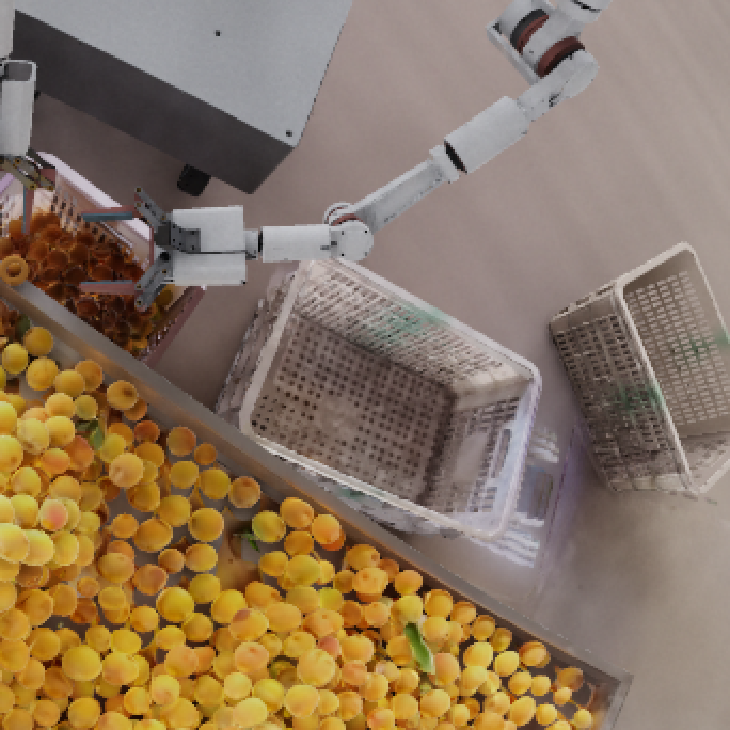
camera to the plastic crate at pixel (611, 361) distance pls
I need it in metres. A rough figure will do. around 1.7 m
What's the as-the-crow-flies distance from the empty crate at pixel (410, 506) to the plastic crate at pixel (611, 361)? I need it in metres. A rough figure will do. around 0.7 m
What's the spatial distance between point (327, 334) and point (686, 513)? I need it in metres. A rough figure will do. around 1.2 m
